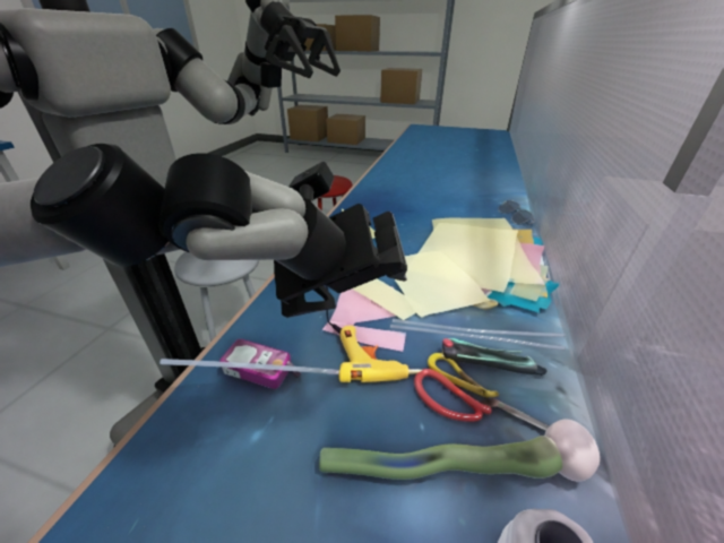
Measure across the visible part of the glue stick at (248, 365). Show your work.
Physical size ≈ 24.5 cm
Edges: (160, 361), (339, 371)
Size in the image = √((339 - 160)² + (371 - 361)²) = 179 px
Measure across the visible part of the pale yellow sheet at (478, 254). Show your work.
Physical size ≈ 21.1 cm
Edges: (423, 245), (512, 261)
Size in the image = √((512 - 423)² + (261 - 245)²) = 90 px
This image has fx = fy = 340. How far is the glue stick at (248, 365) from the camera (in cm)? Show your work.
Distance from the camera = focal length · physical size / size in the image = 340 · 24.5 / 179 = 46.5 cm
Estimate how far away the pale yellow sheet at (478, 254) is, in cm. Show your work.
Distance from the camera = focal length · physical size / size in the image = 340 · 21.1 / 90 = 79.7 cm
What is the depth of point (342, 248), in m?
0.290
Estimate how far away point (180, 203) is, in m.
0.204
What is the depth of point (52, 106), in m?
0.495
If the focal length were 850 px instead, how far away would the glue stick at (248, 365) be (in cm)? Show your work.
Distance from the camera = focal length · physical size / size in the image = 850 · 24.5 / 179 = 116.3 cm
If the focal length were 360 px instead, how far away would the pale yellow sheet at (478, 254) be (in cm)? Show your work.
Distance from the camera = focal length · physical size / size in the image = 360 · 21.1 / 90 = 84.4 cm
